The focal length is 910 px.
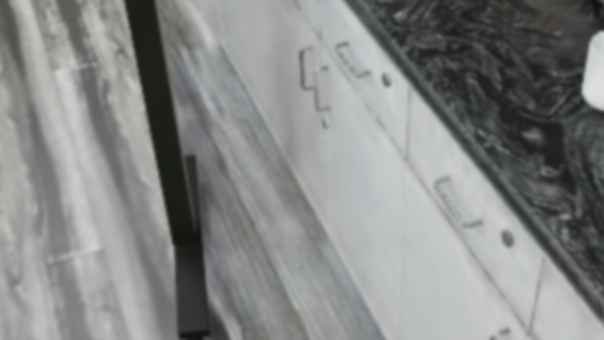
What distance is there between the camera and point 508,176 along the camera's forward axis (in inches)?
46.45

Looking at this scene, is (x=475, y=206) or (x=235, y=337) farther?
(x=235, y=337)

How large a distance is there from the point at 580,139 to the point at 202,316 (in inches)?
42.86

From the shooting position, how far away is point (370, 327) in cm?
210.9

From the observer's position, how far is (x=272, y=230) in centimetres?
236.6

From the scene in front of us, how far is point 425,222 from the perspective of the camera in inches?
59.78

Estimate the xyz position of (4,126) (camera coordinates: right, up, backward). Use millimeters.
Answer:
(-875, 128, -2747)

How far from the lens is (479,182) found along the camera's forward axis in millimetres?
1276

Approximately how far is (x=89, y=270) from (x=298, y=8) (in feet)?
2.847

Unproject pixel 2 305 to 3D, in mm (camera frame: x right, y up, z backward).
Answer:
(-711, -323, -2221)

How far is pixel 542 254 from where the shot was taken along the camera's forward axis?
1.127m

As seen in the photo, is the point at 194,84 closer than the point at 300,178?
No

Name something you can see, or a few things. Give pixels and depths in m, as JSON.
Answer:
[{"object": "base cabinet door", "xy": [460, 337], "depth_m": 1.502}]

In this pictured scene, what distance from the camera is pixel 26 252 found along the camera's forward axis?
7.714 feet

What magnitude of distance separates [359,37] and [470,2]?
0.207m

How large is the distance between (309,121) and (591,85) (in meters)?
0.899

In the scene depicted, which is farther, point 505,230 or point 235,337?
point 235,337

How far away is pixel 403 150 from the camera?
1538 mm
